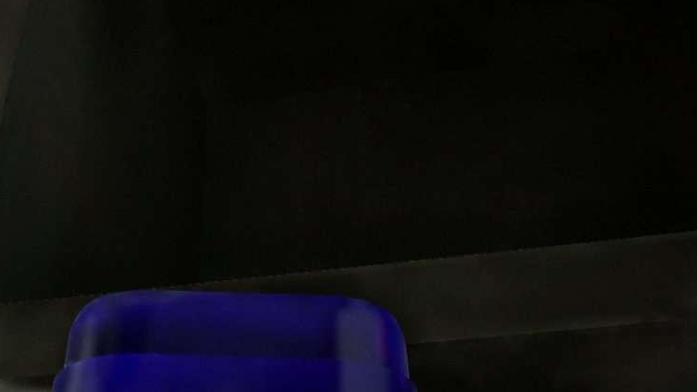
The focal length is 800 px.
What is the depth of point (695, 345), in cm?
15.9
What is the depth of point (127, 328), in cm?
13.2
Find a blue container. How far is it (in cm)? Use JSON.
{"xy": [200, 332], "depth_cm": 13.2}
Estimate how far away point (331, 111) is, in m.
0.455
